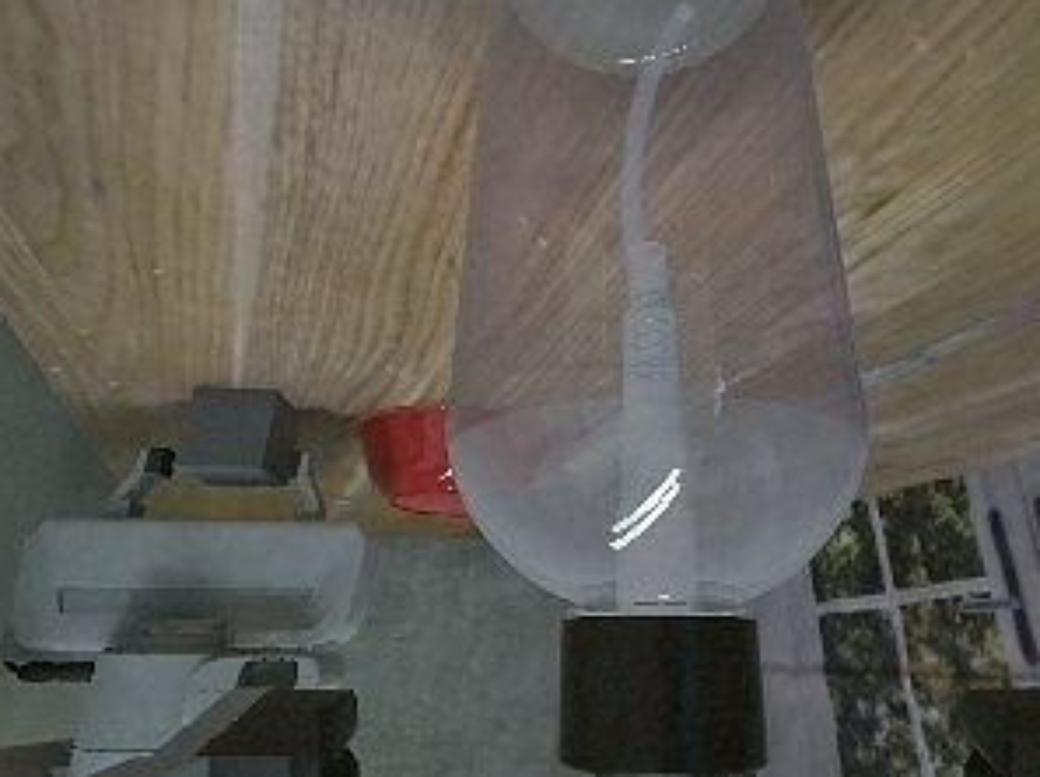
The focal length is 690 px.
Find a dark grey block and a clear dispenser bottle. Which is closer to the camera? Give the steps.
Dark grey block: at (236, 435), depth ≈ 43.8 cm
Clear dispenser bottle: at (674, 379), depth ≈ 8.6 cm
Depths: 8.6 < 43.8
Closer: clear dispenser bottle
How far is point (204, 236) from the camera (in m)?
0.288
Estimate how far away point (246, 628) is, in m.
0.393
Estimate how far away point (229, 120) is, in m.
0.225
